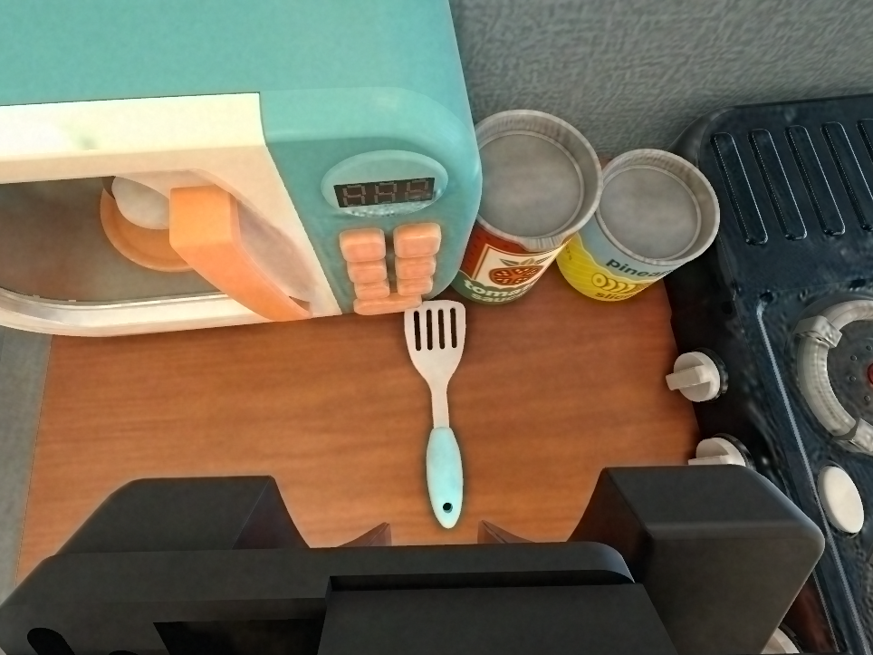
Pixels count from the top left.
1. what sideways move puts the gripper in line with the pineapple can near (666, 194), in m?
right: 0.127 meters
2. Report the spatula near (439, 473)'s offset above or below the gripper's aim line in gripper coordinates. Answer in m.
down: 0.027 meters
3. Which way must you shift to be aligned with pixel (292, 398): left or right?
left
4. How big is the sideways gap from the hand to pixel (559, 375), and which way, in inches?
right: 3.1 inches
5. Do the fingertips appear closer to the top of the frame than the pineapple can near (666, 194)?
no
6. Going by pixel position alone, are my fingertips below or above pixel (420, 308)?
below
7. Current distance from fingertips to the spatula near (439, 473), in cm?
approximately 6.5 centimeters
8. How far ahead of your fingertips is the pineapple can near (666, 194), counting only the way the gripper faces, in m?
approximately 0.122 meters
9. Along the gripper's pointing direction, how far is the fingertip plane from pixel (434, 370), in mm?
approximately 100 millimeters
